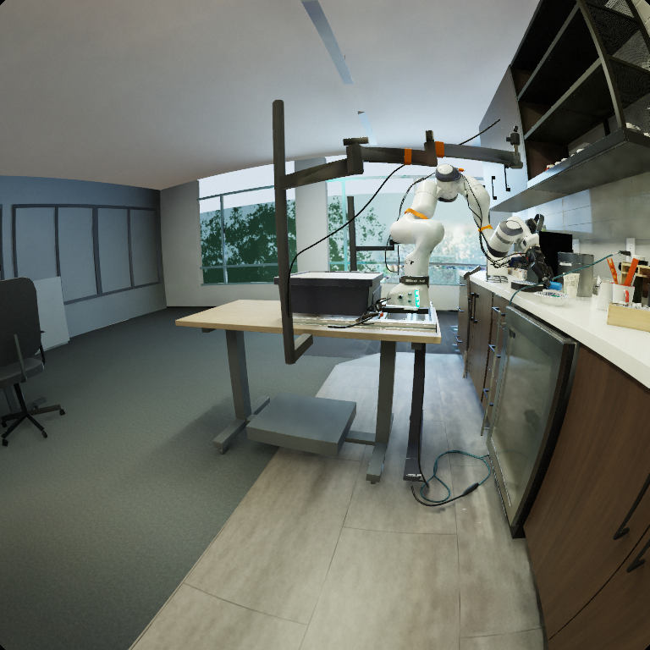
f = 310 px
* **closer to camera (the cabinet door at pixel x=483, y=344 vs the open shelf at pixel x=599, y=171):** The open shelf
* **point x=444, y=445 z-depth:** 159 cm
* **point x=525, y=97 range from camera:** 134 cm
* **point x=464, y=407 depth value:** 199 cm
